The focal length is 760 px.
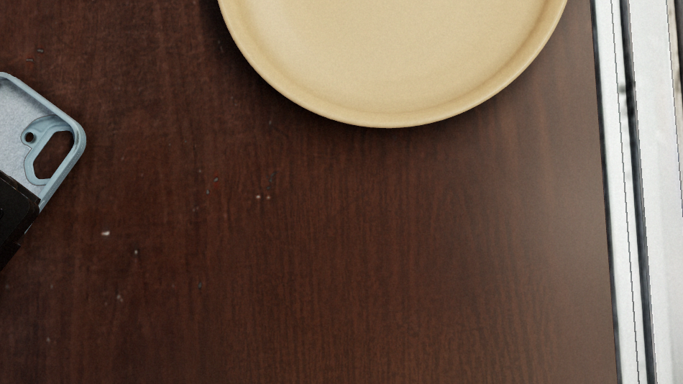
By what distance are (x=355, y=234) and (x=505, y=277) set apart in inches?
3.45

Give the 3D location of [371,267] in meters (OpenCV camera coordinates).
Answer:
(0.017, 0.043, 0.437)

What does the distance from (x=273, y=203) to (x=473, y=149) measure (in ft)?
0.391

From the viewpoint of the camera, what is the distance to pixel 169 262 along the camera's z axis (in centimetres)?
44.7

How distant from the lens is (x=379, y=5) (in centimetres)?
44.4

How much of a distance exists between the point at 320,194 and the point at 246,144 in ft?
0.173

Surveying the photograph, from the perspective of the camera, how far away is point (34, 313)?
0.451 m

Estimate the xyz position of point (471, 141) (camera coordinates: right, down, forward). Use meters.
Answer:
(0.075, -0.029, 0.439)

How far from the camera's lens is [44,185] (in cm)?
45.1

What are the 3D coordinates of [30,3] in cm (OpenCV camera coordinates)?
(-19.1, -11.6, 46.7)

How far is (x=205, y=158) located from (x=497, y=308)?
0.189 m

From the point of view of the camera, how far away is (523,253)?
431 mm

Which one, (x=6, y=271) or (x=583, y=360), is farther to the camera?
(x=6, y=271)

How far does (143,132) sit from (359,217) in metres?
0.139

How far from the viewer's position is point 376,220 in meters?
0.439

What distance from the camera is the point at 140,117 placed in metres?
0.456

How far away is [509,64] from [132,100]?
0.724ft

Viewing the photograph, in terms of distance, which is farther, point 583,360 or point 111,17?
point 111,17

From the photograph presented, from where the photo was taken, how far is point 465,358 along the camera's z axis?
1.408 feet

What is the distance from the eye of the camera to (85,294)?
0.449 meters
